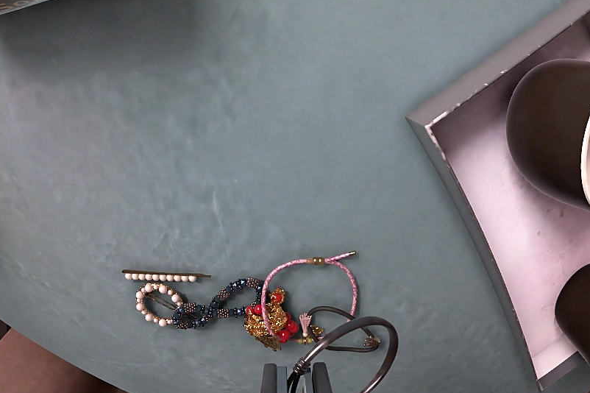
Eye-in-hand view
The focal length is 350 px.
Question: If I want the fingers aimed exactly at the short round black mug located at (552, 115), how do I shift them without going forward, in millimeters?
Answer: 129mm right, then 86mm up

Question: How far is the gold beaded accessory located at (280, 317) laterally from where the fingertips are, in millimeters?
Answer: 3mm left

Question: How should I move, left or right, to get my gripper in line with the dark bead bracelet located at (176, 321)?
Answer: left

Question: Lateral offset, tool tip to the oval pearl hair clip located at (178, 299), in millimeters?
Answer: 75mm left

Question: Along the direction of approach, how far does the oval pearl hair clip located at (178, 299) lie ahead of the tips, in millimeters?
Answer: approx. 121mm

